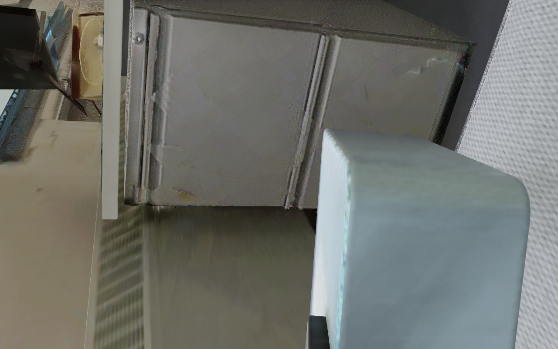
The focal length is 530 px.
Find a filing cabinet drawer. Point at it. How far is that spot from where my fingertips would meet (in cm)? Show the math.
Where the fingertips would meet: at (391, 348), depth: about 16.1 cm
Filing cabinet drawer: at (252, 95), depth: about 99.8 cm
Forward = object depth - fingertip depth = 99.8 - 16.1 = 83.7 cm
Right of the fingertips: about -8.3 cm
Down from the fingertips: about -19.9 cm
Straight-line distance = sqrt(forward^2 + right^2 + down^2) = sqrt(83.7^2 + (-8.3)^2 + (-19.9)^2) = 86.4 cm
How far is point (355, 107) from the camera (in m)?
1.066
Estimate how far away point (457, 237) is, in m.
0.120
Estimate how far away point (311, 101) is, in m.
1.034
